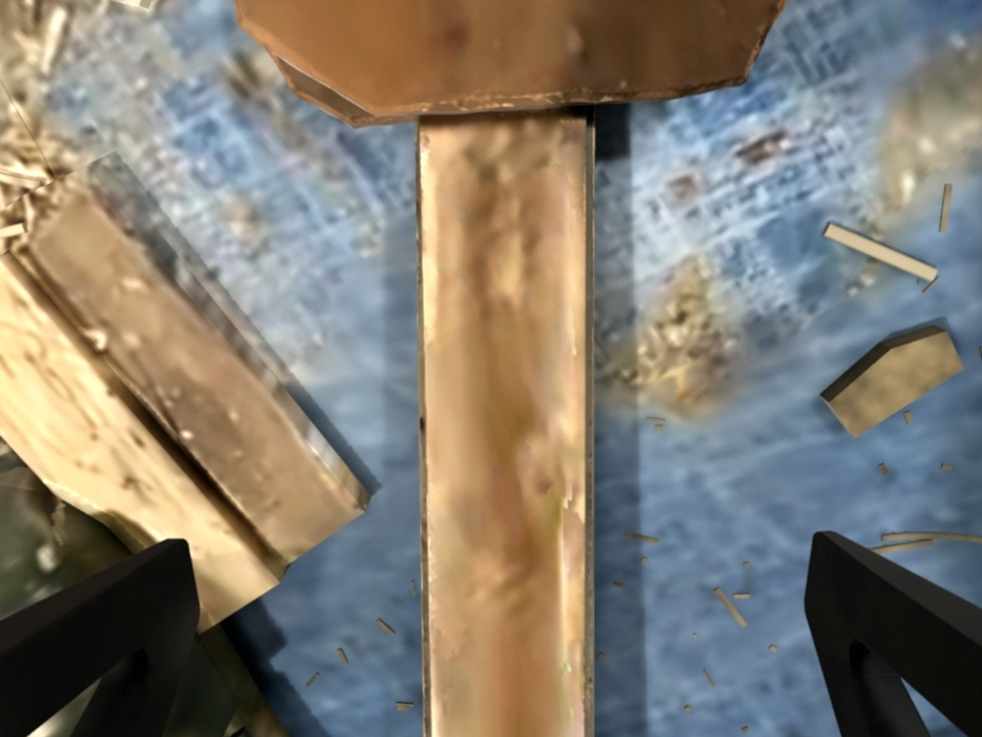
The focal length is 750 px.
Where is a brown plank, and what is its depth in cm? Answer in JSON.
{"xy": [212, 358], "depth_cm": 31.3}
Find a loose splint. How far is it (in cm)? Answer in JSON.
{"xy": [917, 270], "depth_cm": 31.9}
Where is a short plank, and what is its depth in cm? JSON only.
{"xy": [77, 444], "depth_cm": 31.3}
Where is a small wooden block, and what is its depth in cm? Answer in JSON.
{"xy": [872, 378], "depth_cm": 32.0}
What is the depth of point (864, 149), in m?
0.31
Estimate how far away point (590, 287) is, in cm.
27.0
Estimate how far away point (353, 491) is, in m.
0.33
